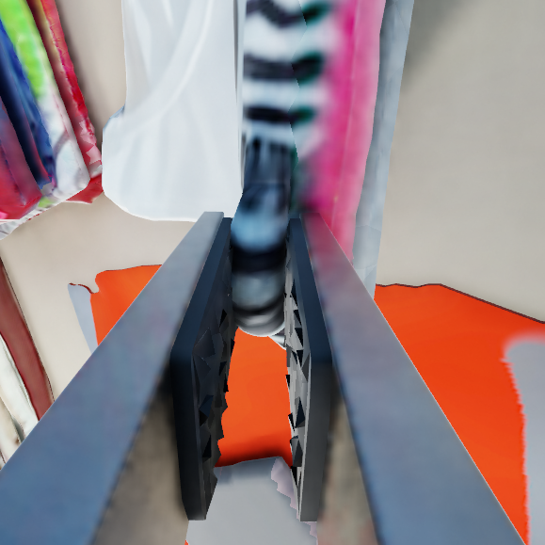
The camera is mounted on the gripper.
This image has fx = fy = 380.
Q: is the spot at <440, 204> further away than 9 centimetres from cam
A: Yes.
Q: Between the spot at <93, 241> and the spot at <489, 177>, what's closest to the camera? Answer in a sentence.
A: Of the spot at <93, 241> and the spot at <489, 177>, the lower depth value goes to the spot at <489, 177>.
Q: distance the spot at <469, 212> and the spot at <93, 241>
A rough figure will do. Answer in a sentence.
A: The estimated distance from the spot at <93, 241> to the spot at <469, 212> is 29 centimetres.
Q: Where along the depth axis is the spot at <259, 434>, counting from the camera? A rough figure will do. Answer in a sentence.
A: The camera is separated from the spot at <259, 434> by 28 centimetres.
